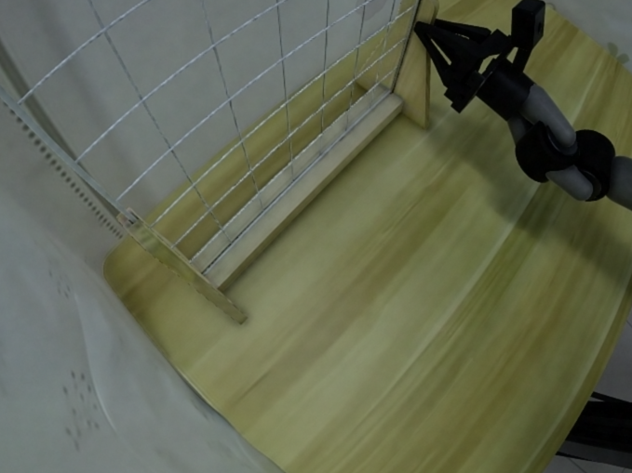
The straight-line distance between the spot at pixel <329, 238> and the wire grid panel near <67, 160> is 32.4cm.
The straight-line distance between the spot at pixel <315, 171> and the spot at pixel <360, 58> is 23.9cm.
The straight-line distance between the spot at pixel <504, 419> and the spot at pixel <476, 252> is 21.4cm.
The straight-line distance between the spot at pixel <468, 143> and the spot at pixel <321, 95> is 22.4cm.
